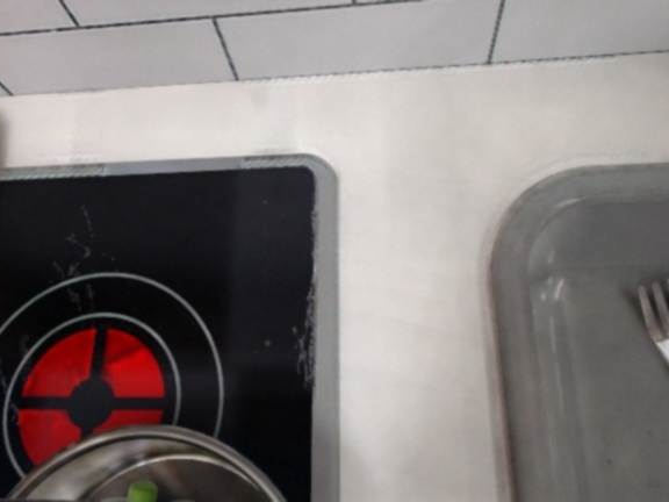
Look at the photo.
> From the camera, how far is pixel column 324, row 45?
220mm.
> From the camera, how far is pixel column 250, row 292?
202mm.
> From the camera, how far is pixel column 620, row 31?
215mm.
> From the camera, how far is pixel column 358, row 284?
204mm.
